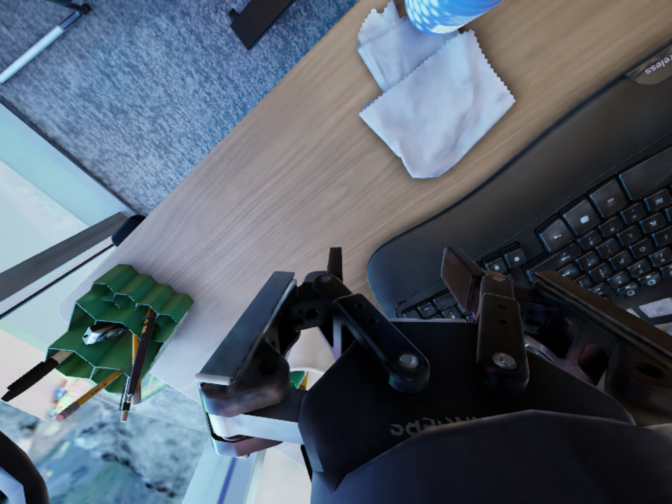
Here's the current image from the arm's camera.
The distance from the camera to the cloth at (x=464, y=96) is 23 centimetres.
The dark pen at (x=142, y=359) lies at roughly 31 centimetres from the camera.
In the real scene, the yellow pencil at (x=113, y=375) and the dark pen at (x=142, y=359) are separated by 4 centimetres, point to point.
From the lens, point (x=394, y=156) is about 27 centimetres away.
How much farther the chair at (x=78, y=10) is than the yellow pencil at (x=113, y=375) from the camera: 47 centimetres.
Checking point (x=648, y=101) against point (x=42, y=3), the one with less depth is point (x=648, y=101).
